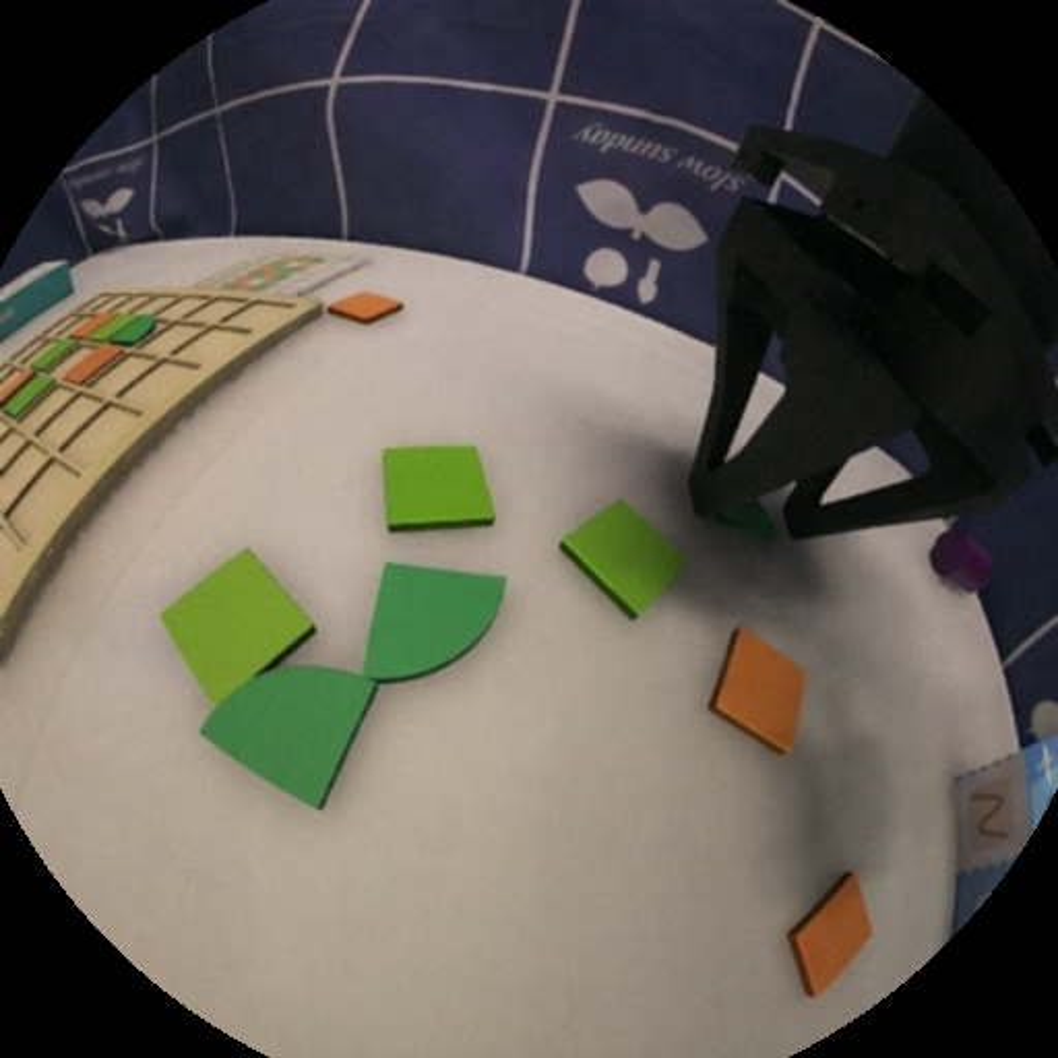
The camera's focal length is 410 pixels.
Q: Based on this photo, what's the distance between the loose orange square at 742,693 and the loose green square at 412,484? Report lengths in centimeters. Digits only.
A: 9.4
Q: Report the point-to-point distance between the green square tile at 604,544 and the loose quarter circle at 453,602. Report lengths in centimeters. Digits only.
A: 4.0
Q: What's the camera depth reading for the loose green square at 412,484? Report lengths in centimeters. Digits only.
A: 9.6
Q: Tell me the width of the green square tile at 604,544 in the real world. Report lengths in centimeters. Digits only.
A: 2.6
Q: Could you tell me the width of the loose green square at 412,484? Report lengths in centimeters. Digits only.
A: 2.6
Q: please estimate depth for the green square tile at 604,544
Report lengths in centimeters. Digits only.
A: 9.9
